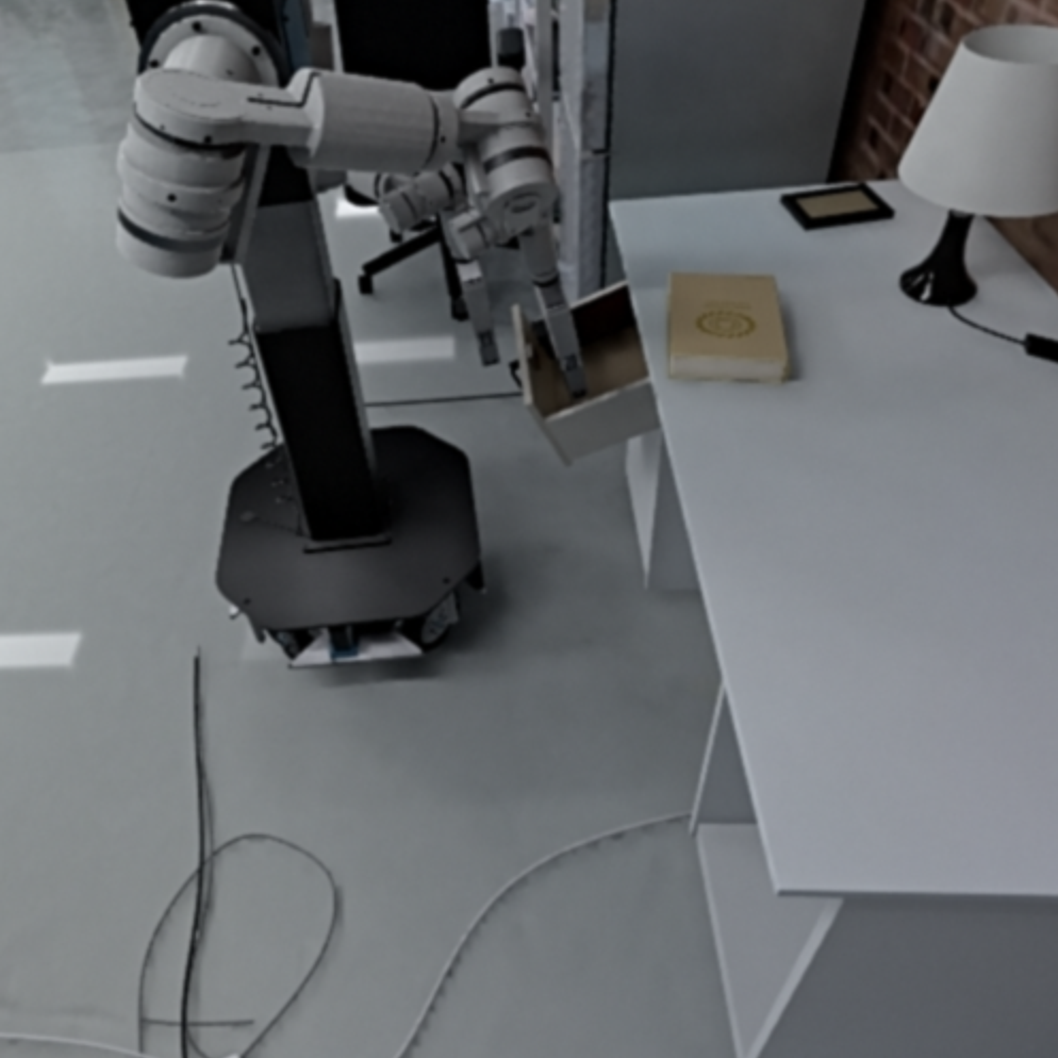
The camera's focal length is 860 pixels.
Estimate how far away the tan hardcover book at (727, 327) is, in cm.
118.2
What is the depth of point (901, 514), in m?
1.01
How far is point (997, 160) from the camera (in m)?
1.09
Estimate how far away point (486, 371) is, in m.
2.47
